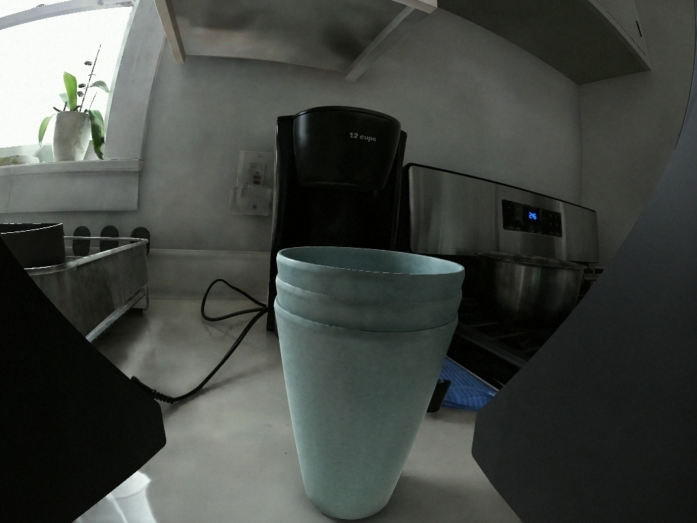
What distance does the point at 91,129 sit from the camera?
1.496ft

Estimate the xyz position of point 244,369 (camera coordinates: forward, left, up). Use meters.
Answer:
(0.333, 0.114, -0.119)

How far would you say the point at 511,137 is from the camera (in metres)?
0.812

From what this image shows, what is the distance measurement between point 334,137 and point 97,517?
1.379 feet

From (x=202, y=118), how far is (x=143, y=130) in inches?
4.79

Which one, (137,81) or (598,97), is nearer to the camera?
(137,81)

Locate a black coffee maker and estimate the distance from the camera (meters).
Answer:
[332,191], 0.527 meters

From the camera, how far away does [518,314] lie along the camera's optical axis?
40.9 cm

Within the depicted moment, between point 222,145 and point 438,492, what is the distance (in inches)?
24.97

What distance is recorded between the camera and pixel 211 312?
1.681 ft

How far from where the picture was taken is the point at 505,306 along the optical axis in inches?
16.56

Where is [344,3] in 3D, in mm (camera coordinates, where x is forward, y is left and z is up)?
(372, 5, 377)

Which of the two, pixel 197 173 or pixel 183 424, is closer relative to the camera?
pixel 183 424

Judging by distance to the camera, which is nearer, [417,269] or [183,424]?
[417,269]

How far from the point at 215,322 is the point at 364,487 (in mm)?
391

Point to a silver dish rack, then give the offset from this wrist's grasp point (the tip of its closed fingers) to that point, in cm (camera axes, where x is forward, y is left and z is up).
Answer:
(102, 288), offset (19.8, 24.0, 1.3)

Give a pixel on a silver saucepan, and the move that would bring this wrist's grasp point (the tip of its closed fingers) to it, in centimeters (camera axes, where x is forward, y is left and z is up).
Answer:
[512, 281], offset (34.4, -23.4, 1.2)

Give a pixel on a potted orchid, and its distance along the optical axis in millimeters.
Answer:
(73, 130), 451 millimeters

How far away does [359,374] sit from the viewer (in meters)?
0.119

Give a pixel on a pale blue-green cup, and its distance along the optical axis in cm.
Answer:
(333,397), 12.4 cm

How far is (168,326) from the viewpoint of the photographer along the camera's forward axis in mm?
421

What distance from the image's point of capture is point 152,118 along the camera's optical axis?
51.9cm

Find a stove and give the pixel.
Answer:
[504,352]
